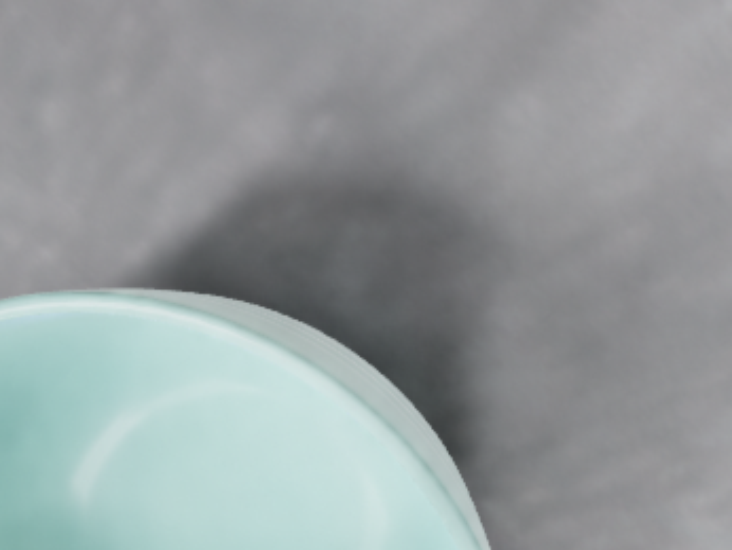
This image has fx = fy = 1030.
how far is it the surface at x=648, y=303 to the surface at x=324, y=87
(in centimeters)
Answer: They're about 7 cm apart.
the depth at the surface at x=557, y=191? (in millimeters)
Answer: 187 mm, roughly.
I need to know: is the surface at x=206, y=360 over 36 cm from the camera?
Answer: Nope.
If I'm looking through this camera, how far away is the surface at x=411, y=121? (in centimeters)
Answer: Looks like 19 cm.
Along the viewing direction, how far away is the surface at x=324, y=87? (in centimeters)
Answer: I'd estimate 19 cm.
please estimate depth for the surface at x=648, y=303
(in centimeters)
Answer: 19 cm.
